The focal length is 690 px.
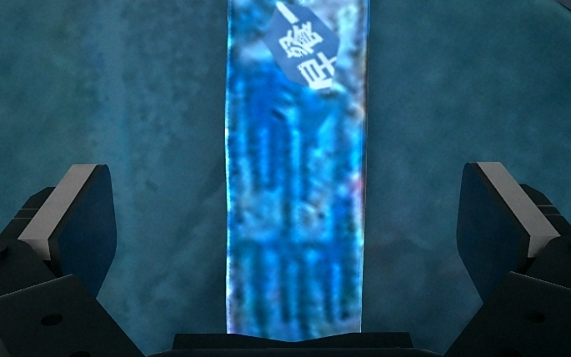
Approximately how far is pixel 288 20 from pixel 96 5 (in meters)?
0.094

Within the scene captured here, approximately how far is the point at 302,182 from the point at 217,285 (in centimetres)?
8.0

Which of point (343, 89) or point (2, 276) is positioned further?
point (343, 89)

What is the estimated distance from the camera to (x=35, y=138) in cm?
28.9

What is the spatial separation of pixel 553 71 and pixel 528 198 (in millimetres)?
174

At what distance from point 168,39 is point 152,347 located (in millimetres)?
131

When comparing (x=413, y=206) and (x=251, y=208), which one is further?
(x=413, y=206)

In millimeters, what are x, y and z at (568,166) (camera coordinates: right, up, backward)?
(117, 5, -288)

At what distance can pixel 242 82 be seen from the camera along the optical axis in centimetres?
23.4

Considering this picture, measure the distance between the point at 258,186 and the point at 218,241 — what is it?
6.3 cm

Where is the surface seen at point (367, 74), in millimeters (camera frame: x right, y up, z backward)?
(28, 35, -235)

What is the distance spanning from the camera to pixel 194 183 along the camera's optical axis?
290 mm

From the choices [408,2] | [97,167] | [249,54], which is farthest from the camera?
[408,2]

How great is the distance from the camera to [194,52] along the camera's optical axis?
28.4cm

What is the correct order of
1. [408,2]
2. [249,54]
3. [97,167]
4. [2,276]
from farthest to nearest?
[408,2] → [249,54] → [97,167] → [2,276]

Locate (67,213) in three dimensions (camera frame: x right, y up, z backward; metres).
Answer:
(-0.039, -0.006, -0.123)

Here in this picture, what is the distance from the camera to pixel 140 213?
29.2cm

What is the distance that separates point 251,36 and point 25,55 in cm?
10.9

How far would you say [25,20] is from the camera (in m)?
0.283

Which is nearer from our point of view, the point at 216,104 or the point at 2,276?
the point at 2,276

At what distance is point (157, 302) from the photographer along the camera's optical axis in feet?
0.973

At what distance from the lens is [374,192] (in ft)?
0.950

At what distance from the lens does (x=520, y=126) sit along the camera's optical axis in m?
0.286
